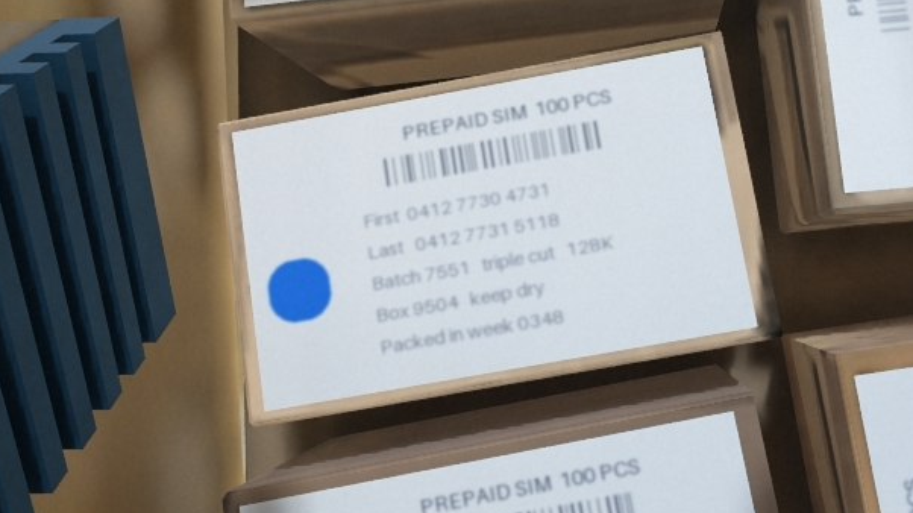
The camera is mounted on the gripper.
alignment offset from the gripper's centerline to the packed box seen at (419, 223):
Left: 1.0 inches and down: 1.7 inches.
pixel (658, 85) left-right offset from the fingertips:
Right: 0.4 inches.
gripper advance to level with the packed box seen at (419, 223):
2.9 inches.
TCP advance needed to reach pixel (658, 85):
3.3 inches.
